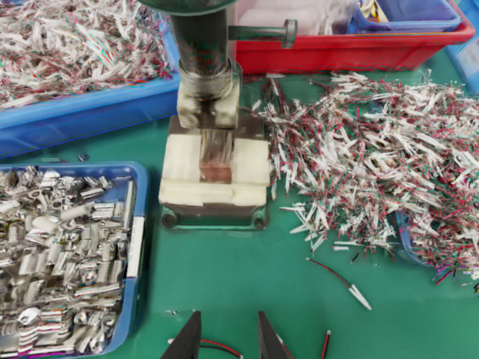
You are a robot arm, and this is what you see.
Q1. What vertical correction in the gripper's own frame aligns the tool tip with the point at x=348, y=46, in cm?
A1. Shift 22 cm up.

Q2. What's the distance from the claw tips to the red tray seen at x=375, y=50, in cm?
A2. roughly 35 cm

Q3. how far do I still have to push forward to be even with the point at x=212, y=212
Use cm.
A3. 9 cm or so.

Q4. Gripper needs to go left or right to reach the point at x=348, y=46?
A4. Right, I think.

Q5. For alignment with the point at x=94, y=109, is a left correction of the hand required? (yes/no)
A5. Yes.

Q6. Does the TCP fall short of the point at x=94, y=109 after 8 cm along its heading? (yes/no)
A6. Yes.

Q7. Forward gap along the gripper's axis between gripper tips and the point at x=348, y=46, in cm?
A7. Roughly 16 cm.

